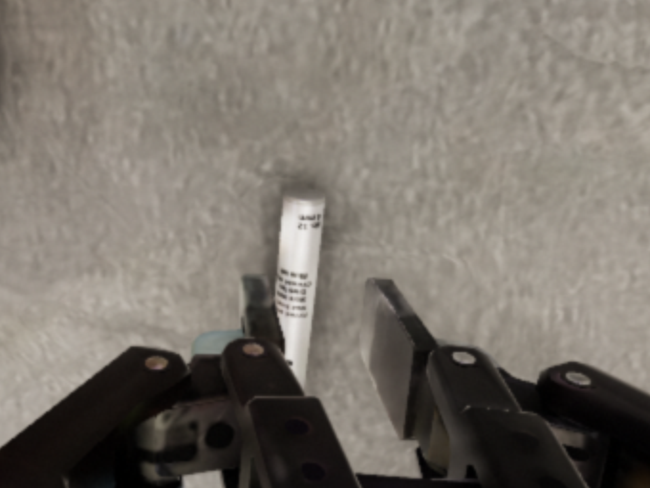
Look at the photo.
How far does the camera sit from the point at x=209, y=259?

8.4 inches

Along the viewing direction, how far away is the point at x=545, y=280?

9.4 inches

If you measured straight from the point at x=173, y=163 to the point at x=324, y=372 with a ruler, what would you get?

3.7 inches

